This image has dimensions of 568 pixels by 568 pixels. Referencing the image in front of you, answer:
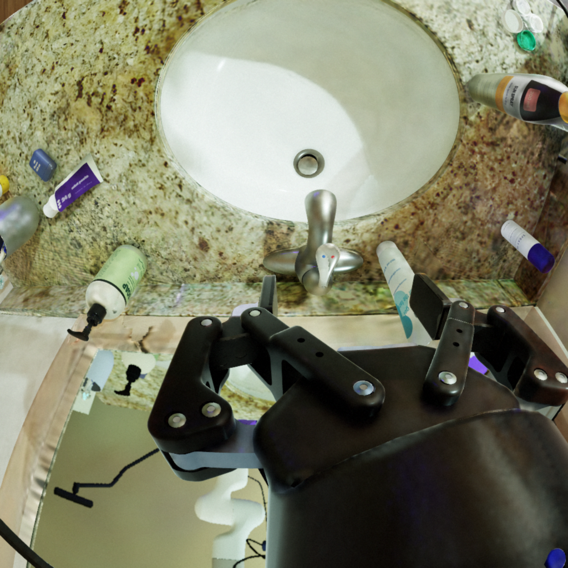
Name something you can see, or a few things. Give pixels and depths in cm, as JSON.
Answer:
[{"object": "blue dental floss box", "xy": [39, 166], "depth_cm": 32.3}, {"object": "soap bottle", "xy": [121, 275], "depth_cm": 39.0}, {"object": "metal bathroom fixture", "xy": [328, 263], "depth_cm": 32.1}, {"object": "blue capped small bottle", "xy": [523, 246], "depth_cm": 35.5}, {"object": "silver faucet", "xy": [324, 207], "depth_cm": 32.8}, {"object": "purple toothpaste tube", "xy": [69, 193], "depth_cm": 35.8}]

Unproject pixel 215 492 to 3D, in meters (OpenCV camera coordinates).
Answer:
(-0.073, 0.223, 0.249)

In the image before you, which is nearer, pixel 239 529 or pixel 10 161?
pixel 239 529

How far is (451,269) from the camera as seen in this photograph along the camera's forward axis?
0.47 meters

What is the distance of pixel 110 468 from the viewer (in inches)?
10.06

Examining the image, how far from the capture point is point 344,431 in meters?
0.07

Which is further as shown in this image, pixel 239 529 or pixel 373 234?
pixel 373 234

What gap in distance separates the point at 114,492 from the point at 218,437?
1.027 ft

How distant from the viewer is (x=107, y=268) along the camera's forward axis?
38.5cm

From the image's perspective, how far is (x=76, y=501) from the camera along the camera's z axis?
0.696ft

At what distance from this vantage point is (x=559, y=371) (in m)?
0.07

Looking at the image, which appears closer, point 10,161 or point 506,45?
point 506,45

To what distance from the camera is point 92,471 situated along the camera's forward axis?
248mm

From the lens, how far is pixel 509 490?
0.02 m

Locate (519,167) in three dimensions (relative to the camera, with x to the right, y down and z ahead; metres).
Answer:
(0.385, -0.190, 0.339)

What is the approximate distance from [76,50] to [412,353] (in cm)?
50.0

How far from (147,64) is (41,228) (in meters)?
0.37

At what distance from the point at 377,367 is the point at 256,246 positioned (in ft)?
1.25
